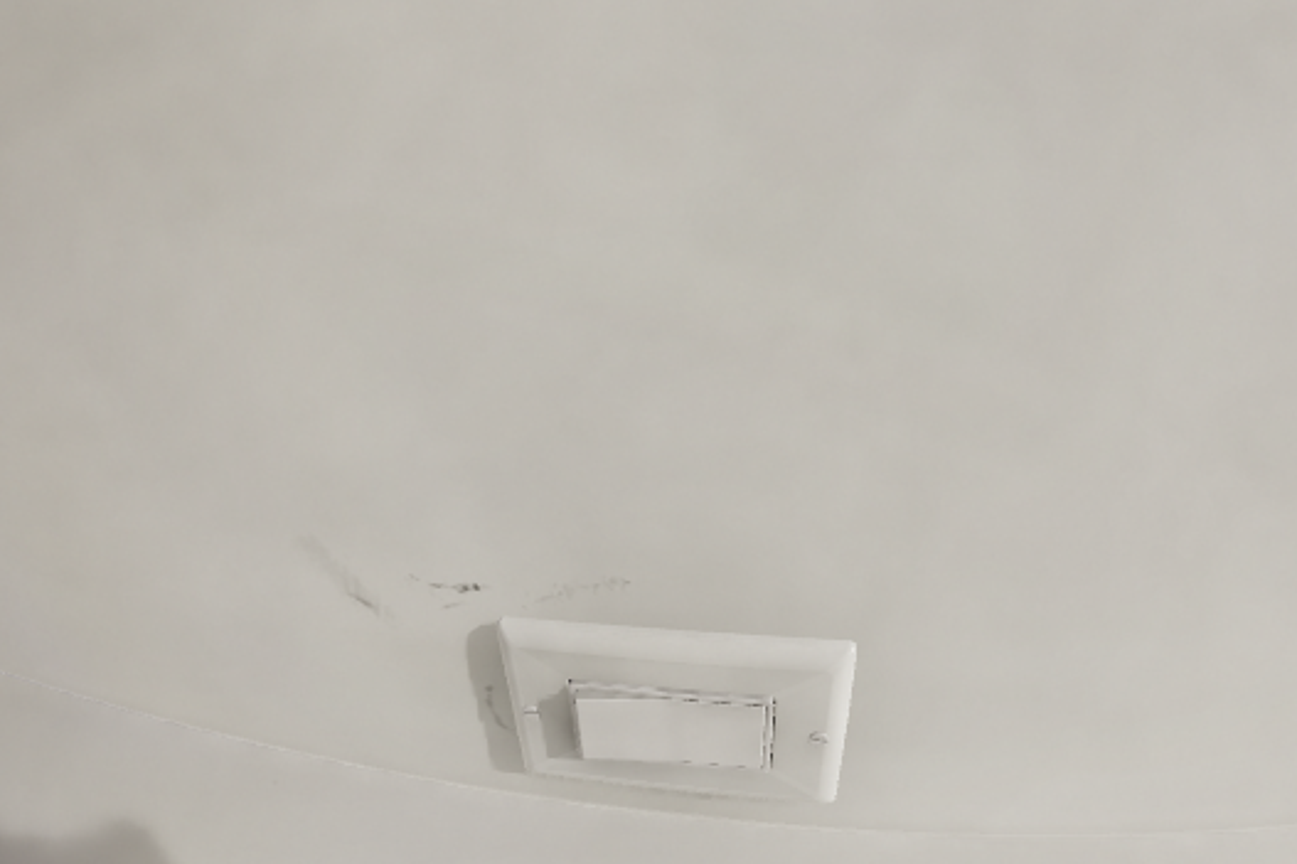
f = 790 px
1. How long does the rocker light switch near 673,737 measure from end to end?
2.4 in
